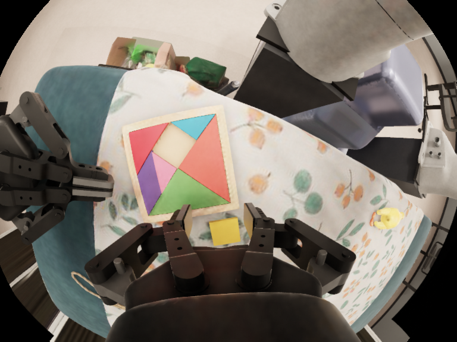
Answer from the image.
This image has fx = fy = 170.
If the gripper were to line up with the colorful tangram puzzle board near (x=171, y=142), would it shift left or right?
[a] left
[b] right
[a] left

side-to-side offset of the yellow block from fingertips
6 mm right

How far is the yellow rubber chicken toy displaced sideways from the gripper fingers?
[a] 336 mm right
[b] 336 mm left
[a] 336 mm right

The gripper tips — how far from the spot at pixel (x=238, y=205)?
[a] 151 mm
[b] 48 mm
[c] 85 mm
[b] 48 mm

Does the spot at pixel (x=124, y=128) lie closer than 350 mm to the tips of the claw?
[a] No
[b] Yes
[b] Yes

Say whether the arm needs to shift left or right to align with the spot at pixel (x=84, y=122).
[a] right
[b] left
[b] left

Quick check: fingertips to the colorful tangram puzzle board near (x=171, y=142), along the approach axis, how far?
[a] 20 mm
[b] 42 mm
[b] 42 mm

